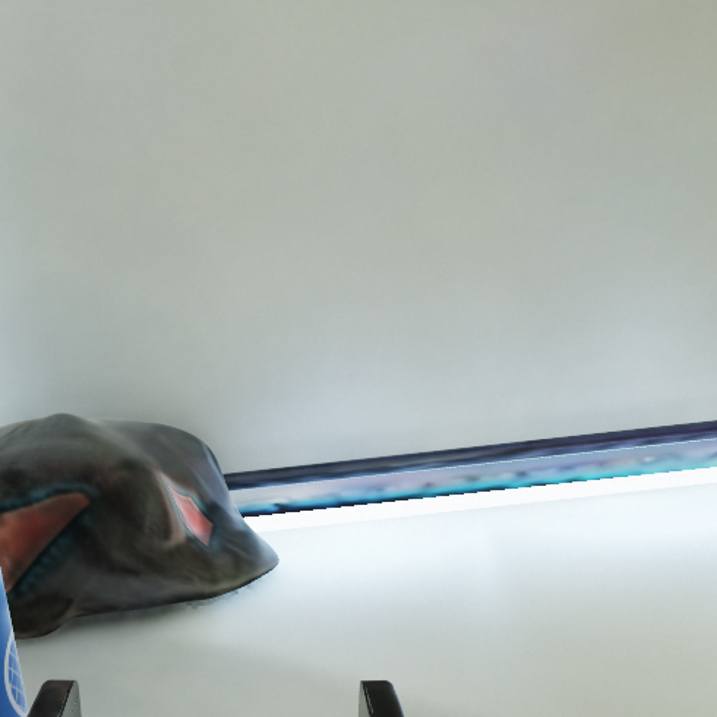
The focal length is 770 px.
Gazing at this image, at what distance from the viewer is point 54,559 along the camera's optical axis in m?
0.410

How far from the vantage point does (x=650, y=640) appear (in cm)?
37.1

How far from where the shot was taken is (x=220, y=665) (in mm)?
364

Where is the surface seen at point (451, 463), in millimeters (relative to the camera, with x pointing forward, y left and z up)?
(606, -68, -85)

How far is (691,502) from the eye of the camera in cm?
60.1

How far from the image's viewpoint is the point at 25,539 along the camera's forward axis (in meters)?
0.406

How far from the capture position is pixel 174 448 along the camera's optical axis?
520 mm

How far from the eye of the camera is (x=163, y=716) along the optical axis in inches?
12.39

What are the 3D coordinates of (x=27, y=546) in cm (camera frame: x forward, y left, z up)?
(40.7, 18.9, -10.7)

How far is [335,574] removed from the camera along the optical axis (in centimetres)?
49.1

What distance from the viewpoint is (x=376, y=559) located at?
516 millimetres
